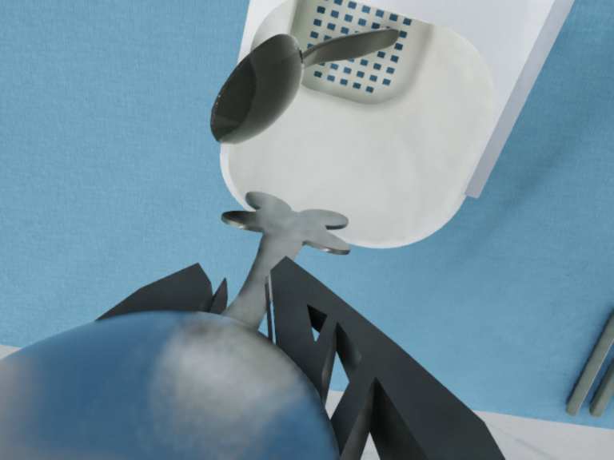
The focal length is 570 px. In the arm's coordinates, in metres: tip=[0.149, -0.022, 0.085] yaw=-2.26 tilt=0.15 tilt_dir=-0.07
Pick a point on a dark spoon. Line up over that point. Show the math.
Dark spoon: pixel (254, 90)
Spot straight below the gripper: (317, 52)
Offset right in the image ≈ -0.013 m
Offset up in the image ≈ 0.003 m
Image right, in the arm's axes = (cos(yaw), sin(yaw)) = (cos(-2.26), sin(-2.26)) = (-0.636, -0.772)
Image up, in the arm's axes = (-sin(yaw), cos(yaw)) = (0.772, -0.636)
Move = offset right · image right + offset up · image up = -0.013 · (-0.636, -0.772) + 0.003 · (0.772, -0.636) = (0.011, 0.008) m
Goal = tip + move = (0.149, -0.022) + (0.011, 0.008) = (0.160, -0.014) m
Length of the move = √(0.011² + 0.008²) = 0.014 m
Lined up already (within 0.02 m)? 0.014 < 0.02, so yes
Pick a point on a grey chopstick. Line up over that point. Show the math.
Grey chopstick: pixel (609, 338)
Spot straight below the gripper: (317, 52)
Offset right in the image ≈ 0.176 m
Offset up in the image ≈ -0.183 m
Image right, in the arm's axes = (cos(yaw), sin(yaw)) = (cos(-2.26), sin(-2.26)) = (-0.636, -0.772)
Image up, in the arm's axes = (-sin(yaw), cos(yaw)) = (0.772, -0.636)
Move = offset right · image right + offset up · image up = 0.176 · (-0.636, -0.772) + (-0.183) · (0.772, -0.636) = (-0.253, -0.019) m
Goal = tip + move = (0.149, -0.022) + (-0.253, -0.019) = (-0.104, -0.041) m
Length of the move = √((-0.253)² + (-0.019)²) = 0.254 m
Lined up already (within 0.02 m)? 0.254 ≥ 0.02, so no
